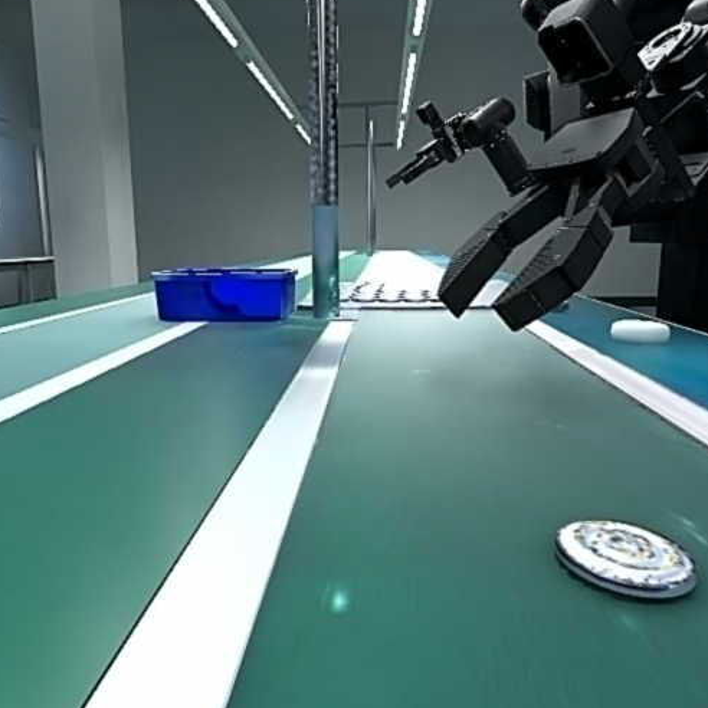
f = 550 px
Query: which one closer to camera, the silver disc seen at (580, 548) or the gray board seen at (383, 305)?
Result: silver disc
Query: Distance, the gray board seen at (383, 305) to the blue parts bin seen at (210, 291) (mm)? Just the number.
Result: 309
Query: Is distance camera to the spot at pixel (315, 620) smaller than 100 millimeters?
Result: No
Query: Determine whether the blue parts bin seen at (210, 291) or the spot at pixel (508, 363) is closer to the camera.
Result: spot at pixel (508, 363)
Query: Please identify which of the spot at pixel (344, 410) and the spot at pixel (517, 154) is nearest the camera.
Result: spot at pixel (344, 410)
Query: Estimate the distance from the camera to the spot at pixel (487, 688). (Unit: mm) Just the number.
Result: 163
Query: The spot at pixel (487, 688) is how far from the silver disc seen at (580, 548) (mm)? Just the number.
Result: 77
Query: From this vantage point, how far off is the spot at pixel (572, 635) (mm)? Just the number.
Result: 185
